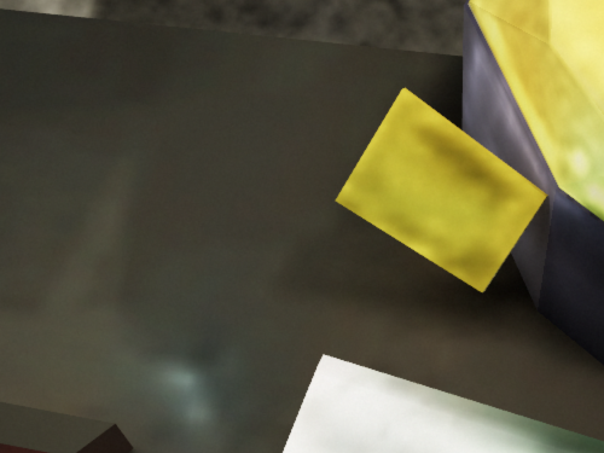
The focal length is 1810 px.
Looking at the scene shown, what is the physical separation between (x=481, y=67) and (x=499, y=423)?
0.260 feet

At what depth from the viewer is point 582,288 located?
1.217ft

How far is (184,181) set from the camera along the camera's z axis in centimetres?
41.4

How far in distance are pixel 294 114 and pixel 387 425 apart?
10.8cm

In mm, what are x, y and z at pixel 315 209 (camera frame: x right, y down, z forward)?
(3, -4, 410)

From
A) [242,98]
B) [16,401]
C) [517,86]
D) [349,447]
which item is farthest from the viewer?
[242,98]

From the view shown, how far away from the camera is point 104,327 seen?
0.397 m

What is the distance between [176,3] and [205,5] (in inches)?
0.86

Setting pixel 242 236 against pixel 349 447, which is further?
pixel 242 236

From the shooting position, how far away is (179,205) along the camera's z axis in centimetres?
41.1

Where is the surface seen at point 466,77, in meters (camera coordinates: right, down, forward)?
(0.035, -0.032, 0.389)

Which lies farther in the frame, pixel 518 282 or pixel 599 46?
pixel 518 282

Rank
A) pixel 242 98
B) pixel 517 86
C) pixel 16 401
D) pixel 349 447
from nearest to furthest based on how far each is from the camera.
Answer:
pixel 349 447
pixel 517 86
pixel 16 401
pixel 242 98

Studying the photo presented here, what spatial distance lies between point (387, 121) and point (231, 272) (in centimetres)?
6.9

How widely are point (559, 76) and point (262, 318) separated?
3.72 inches

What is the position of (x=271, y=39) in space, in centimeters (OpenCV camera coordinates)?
(-0.7, -4.5, 43.2)

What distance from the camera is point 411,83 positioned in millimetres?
425

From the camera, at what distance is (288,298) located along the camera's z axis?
0.399 metres

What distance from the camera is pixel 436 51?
1336mm

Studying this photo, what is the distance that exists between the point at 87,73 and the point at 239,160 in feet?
0.143

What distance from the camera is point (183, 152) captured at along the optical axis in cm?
41.8

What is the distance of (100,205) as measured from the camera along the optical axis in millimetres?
411

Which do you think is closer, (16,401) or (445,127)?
(445,127)
